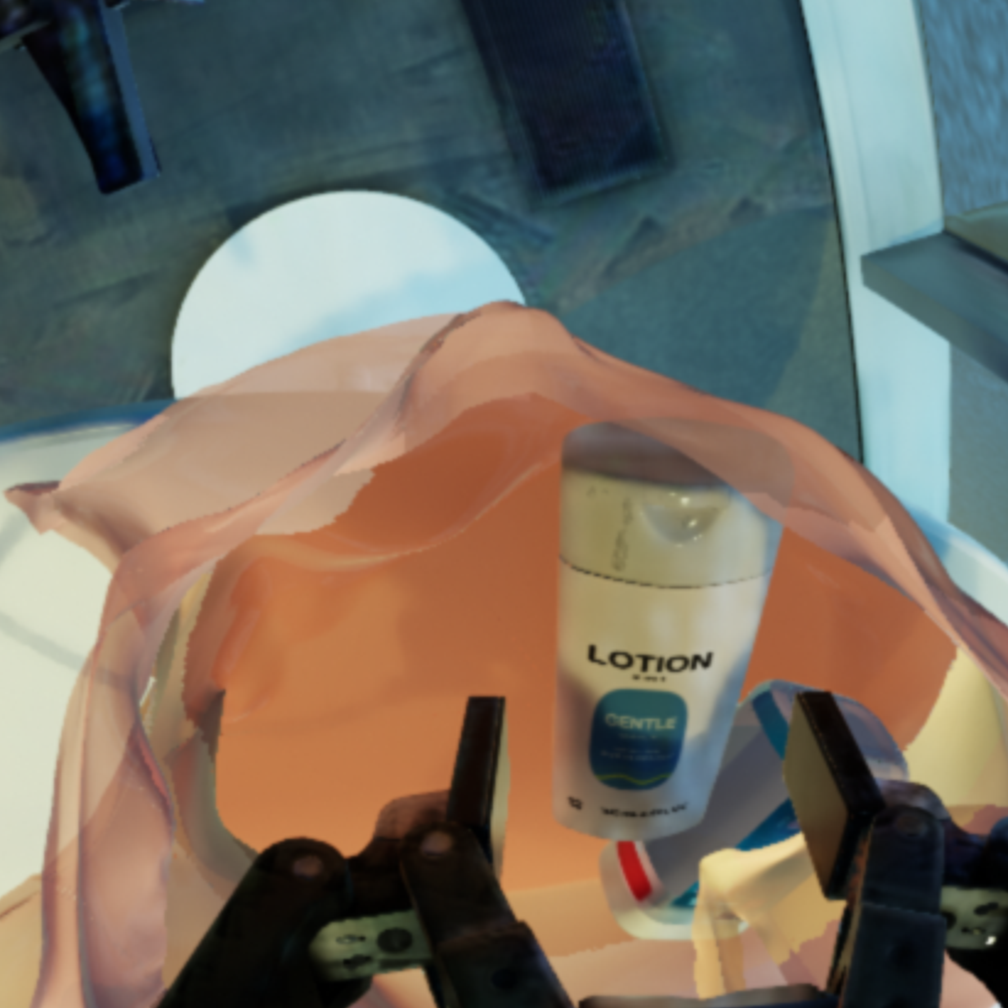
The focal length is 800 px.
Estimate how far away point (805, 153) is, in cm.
118.2
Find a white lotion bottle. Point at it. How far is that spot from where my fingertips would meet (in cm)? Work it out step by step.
Where the fingertips would meet: pixel (648, 724), depth ≈ 15.8 cm
White lotion bottle: pixel (633, 722), depth ≈ 18.1 cm
Ahead = object depth - fingertip depth = 18.1 - 15.8 = 2.3 cm
Right of the fingertips ≈ -0.1 cm
Down from the fingertips ≈ 0.5 cm
Total distance = √(ahead² + right² + down²) = √(2.3² + (-0.1)² + 0.5²) = 2.4 cm
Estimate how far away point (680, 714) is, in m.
0.180
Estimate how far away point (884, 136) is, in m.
1.174
